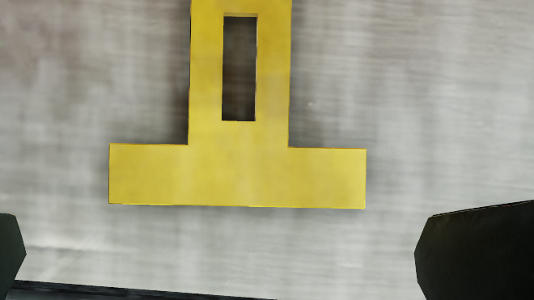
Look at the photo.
From the wrist cam's viewpoint, getting the tool on pixel 387,291 means going down.
The horizontal offset in the image from the tool tip to pixel 387,291 is 6 centimetres to the right.
From the fingertips, the distance to pixel 119,104 comes to 7 centimetres.
In the pointing direction, the distance still to close between the jaws and pixel 387,291 is 3 centimetres.
